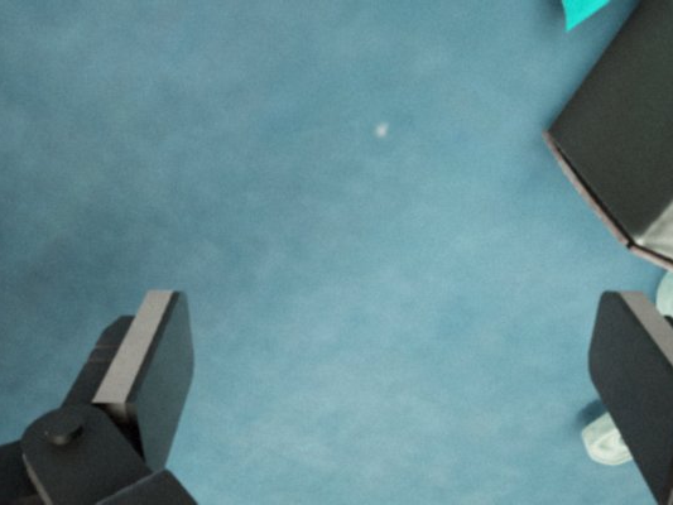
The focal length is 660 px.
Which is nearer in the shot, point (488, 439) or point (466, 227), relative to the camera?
point (466, 227)

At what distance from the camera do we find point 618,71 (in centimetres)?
25.3

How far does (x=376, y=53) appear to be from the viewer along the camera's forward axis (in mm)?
271

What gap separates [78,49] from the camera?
0.27 meters

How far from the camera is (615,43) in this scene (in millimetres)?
262

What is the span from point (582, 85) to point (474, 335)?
142 mm

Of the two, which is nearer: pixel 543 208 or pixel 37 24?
pixel 37 24

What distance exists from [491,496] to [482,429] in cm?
6.6

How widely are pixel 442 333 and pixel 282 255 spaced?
97 mm

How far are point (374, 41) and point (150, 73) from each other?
0.09 metres

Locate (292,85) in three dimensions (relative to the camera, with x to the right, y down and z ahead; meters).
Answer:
(-0.019, -0.070, 0.279)

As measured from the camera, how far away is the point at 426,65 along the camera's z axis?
0.27 m

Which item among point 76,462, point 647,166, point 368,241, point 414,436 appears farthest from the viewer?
point 414,436

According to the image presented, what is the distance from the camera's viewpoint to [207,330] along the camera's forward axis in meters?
0.35

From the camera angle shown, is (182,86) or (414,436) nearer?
(182,86)

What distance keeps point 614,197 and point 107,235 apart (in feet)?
0.74

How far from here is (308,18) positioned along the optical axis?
0.26 metres

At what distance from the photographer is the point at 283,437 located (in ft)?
1.32

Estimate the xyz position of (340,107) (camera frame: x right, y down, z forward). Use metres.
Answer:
(0.002, -0.062, 0.284)

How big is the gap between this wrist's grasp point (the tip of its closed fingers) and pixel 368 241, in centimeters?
17.8

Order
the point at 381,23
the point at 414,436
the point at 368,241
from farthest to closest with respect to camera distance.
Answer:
the point at 414,436
the point at 368,241
the point at 381,23

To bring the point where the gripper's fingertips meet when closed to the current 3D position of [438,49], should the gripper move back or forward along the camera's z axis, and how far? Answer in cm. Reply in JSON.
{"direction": "forward", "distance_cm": 12.5}

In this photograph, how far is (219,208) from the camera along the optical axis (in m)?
0.31

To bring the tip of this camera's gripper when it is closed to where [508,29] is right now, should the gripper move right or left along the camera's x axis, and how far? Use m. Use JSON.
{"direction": "right", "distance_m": 0.057}

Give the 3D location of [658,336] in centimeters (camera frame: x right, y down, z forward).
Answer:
(5.7, 1.5, 11.8)

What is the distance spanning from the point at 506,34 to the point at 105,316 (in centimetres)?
24.0

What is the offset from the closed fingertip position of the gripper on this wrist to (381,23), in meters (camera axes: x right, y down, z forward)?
(0.006, -0.105, 0.119)
